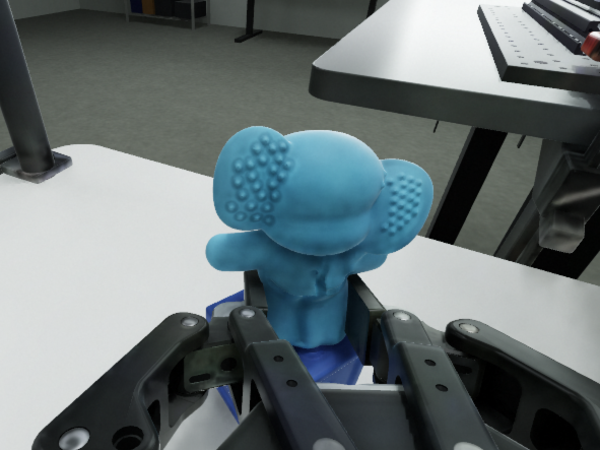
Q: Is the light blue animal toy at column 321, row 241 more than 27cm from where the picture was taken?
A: no
